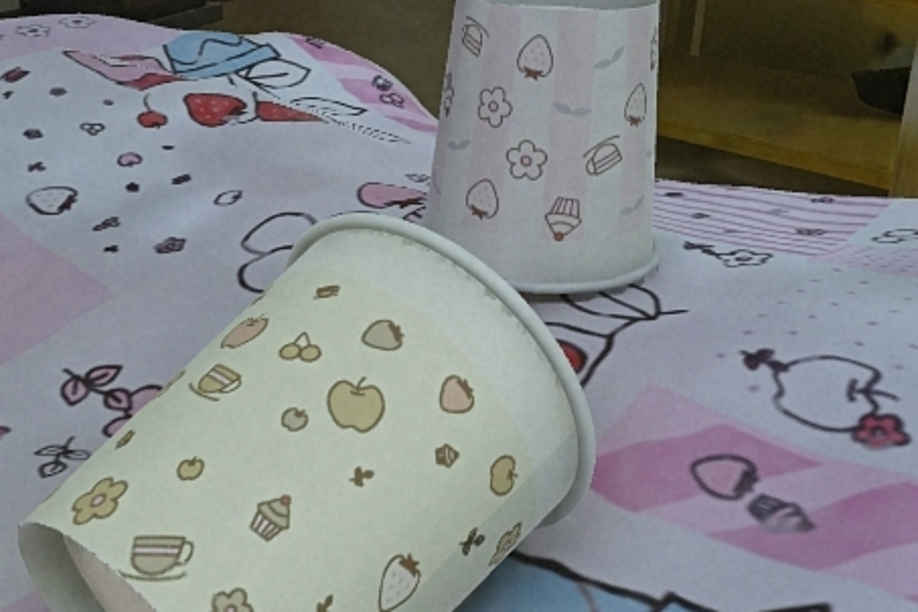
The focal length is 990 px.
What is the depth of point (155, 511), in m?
0.132
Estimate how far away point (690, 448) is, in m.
0.207
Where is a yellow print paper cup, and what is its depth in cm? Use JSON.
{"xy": [181, 570], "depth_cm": 12.7}
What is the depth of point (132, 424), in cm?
15.0
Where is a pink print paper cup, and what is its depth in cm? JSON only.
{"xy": [586, 110], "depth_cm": 24.8}
